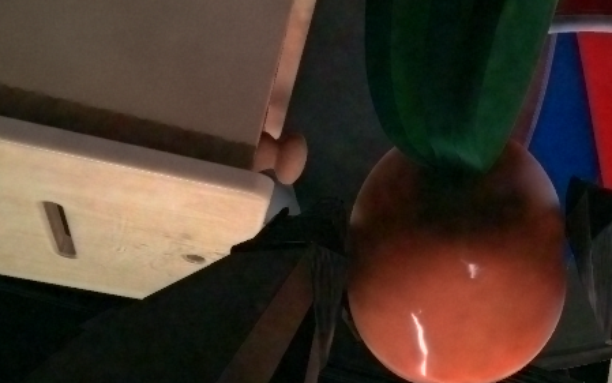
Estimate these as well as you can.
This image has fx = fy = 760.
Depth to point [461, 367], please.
12.6 cm
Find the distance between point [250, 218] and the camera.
28.6 cm
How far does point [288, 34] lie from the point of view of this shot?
34.7 cm
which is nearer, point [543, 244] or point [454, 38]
point [454, 38]
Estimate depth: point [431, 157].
11.7 cm
